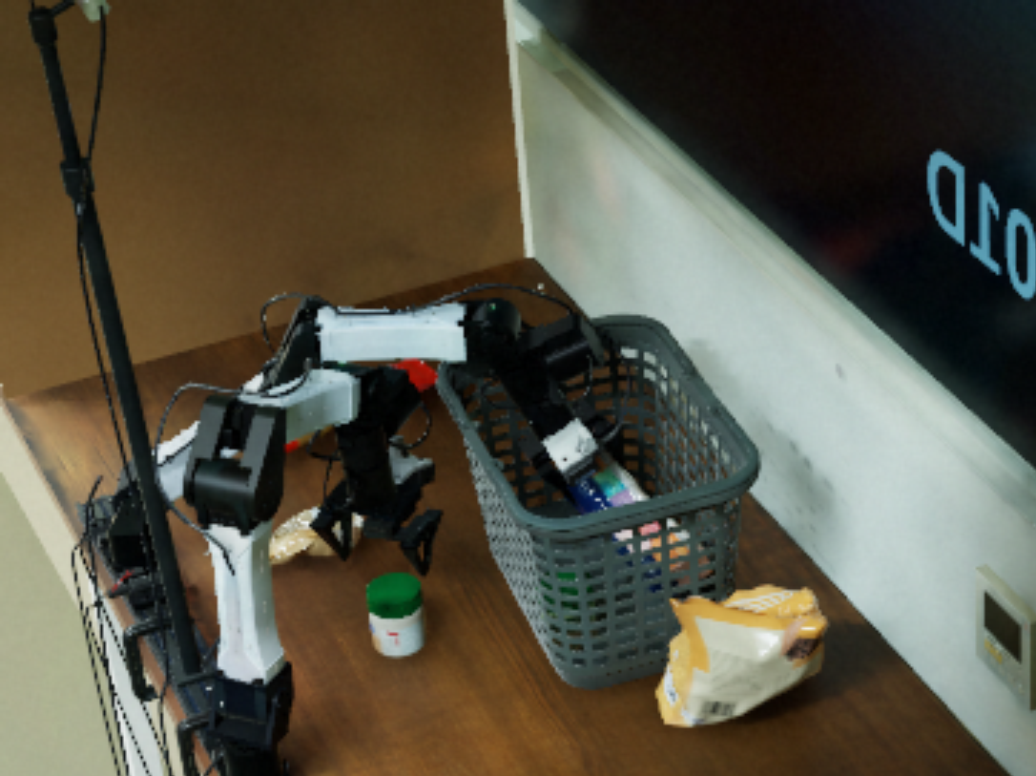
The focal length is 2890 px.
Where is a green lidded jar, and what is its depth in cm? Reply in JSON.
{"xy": [404, 631], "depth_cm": 351.8}
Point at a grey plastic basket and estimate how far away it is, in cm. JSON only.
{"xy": [631, 622], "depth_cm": 353.3}
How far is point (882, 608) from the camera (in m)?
3.51
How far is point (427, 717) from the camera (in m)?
3.44
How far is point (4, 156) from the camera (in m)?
3.92
